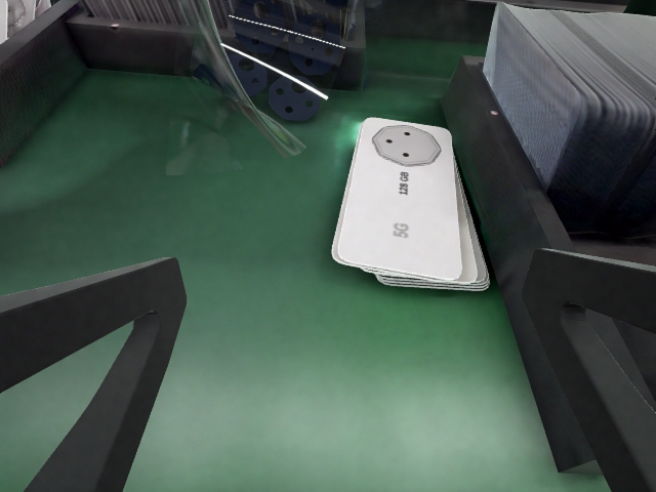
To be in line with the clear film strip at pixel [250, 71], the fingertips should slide 3.2 inches to the left.
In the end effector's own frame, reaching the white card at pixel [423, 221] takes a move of 2.3 inches to the right, 1.8 inches down and 5.4 inches forward.
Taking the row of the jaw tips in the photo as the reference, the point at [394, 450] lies below it.
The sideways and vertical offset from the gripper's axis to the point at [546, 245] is 4.4 inches to the right and 1.6 inches down.
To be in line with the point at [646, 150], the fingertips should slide 6.8 inches to the right.
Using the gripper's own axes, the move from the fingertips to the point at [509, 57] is 5.2 inches to the right, 2.0 inches up and 8.9 inches forward.
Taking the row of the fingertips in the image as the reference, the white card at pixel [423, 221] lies above it.
